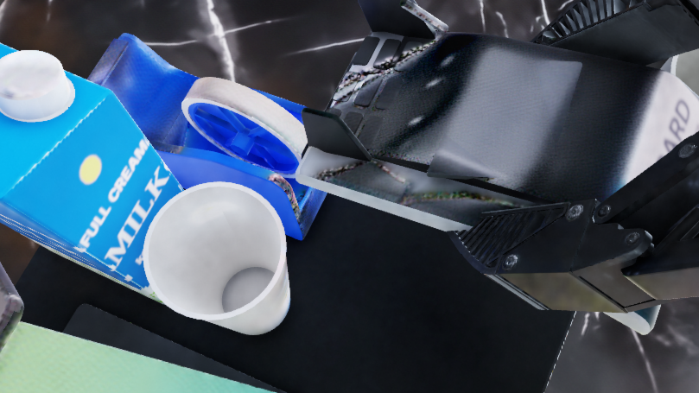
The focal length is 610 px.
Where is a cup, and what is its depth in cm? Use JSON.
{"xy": [216, 250], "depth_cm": 36.6}
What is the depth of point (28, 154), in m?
0.227
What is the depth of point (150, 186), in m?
0.317
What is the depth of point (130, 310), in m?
0.411
